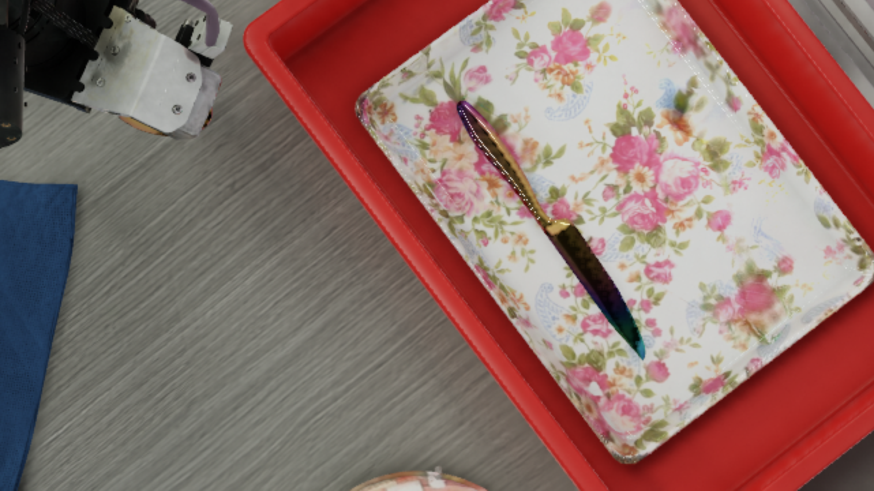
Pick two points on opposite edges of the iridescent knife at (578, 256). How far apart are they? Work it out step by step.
Actual size ≈ 19.7 cm
Edge pixels: (461, 100), (644, 344)
Size in the image = √((644 − 461)² + (344 − 100)²) = 305 px
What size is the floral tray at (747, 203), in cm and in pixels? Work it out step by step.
Actual size ≈ 29.7 cm
Edge pixels: (478, 8), (756, 372)
Size in the image = √((756 − 478)² + (372 − 8)²) = 458 px
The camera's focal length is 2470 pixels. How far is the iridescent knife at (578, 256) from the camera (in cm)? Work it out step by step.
Distance from the camera = focal length × actual size / size in the image = 2470 × 19.7 / 305 = 159.5 cm
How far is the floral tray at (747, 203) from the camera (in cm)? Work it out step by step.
Distance from the camera = focal length × actual size / size in the image = 2470 × 29.7 / 458 = 160.2 cm
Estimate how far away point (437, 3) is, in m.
1.629
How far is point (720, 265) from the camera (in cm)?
160.5
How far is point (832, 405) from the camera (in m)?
1.597
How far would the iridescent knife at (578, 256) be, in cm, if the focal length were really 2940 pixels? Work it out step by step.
Distance from the camera = focal length × actual size / size in the image = 2940 × 19.7 / 305 = 189.9 cm
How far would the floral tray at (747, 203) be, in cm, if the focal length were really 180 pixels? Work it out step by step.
Distance from the camera = focal length × actual size / size in the image = 180 × 29.7 / 458 = 11.7 cm
